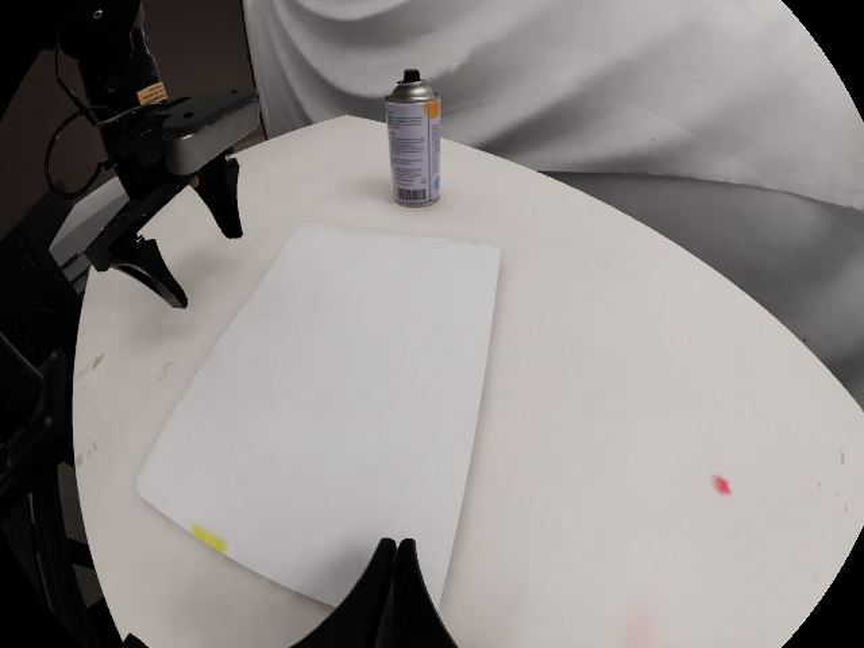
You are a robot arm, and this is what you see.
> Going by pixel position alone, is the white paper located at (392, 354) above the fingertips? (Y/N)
Y.
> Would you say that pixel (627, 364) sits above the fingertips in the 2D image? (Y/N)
Y.
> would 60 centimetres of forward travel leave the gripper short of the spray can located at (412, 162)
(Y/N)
N
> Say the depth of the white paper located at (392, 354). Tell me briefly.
Maybe 22.8 centimetres.
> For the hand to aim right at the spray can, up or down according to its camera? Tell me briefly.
Up, in the image.
